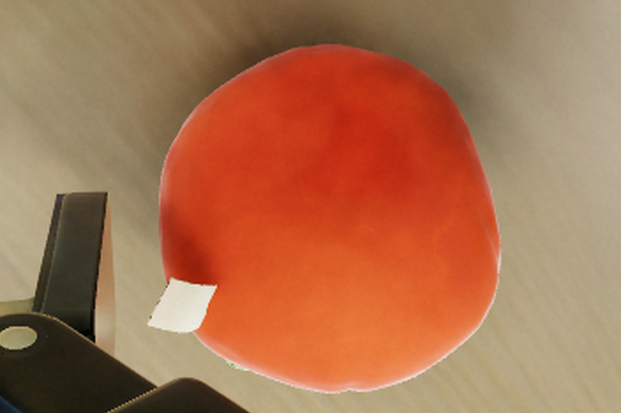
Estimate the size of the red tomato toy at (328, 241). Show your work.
True span ≈ 5.0 cm
Edges: (314, 391), (347, 45)
Apparent span = √((347 - 314)² + (391 - 45)²) = 348 px
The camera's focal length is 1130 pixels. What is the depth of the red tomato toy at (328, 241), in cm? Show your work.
Distance = focal length · true span / apparent span = 1130 · 5.0 / 348 = 16.2 cm
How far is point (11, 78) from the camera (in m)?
0.19
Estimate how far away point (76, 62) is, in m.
0.19
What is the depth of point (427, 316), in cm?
15.2
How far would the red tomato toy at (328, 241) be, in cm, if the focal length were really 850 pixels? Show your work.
Distance = focal length · true span / apparent span = 850 · 5.0 / 348 = 12.2 cm
